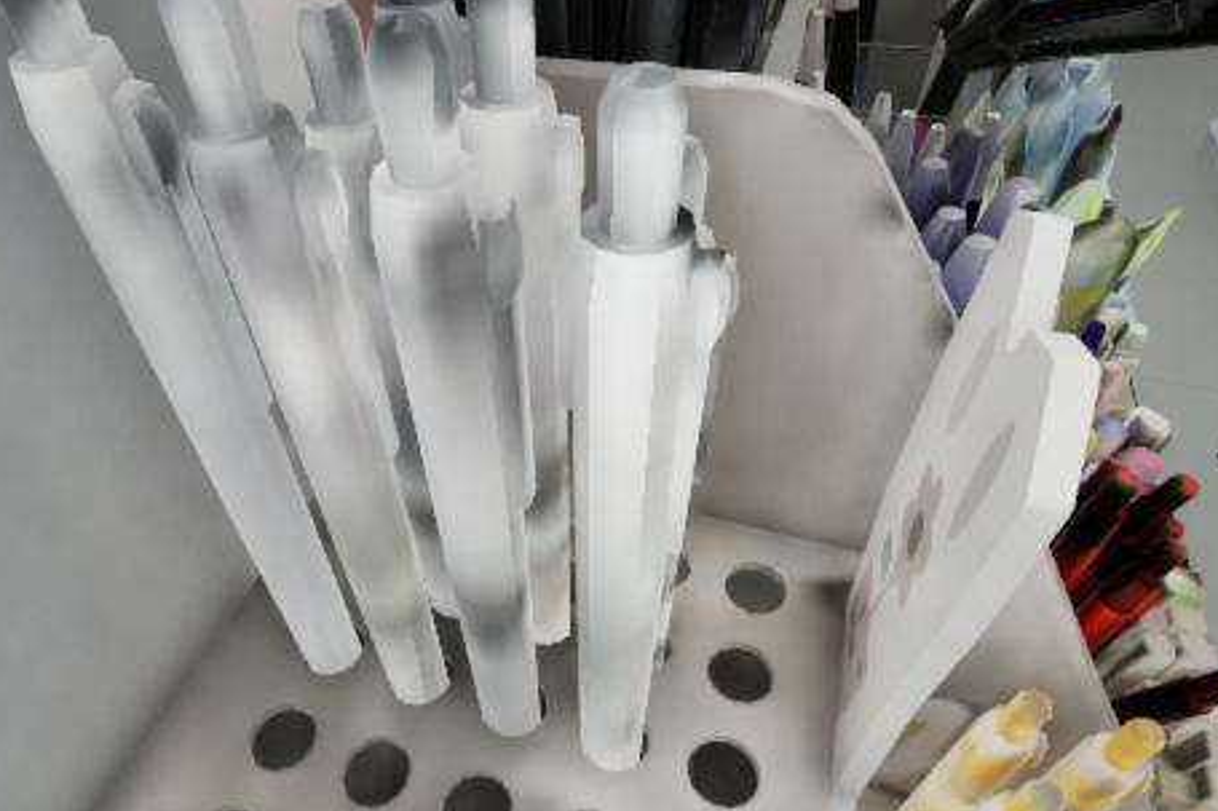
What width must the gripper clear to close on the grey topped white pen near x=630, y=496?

Around 0.013 m.

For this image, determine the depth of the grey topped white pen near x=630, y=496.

Around 0.084 m.

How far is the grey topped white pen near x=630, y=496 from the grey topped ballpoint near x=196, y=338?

Around 0.056 m.

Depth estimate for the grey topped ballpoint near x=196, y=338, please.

Around 0.096 m.

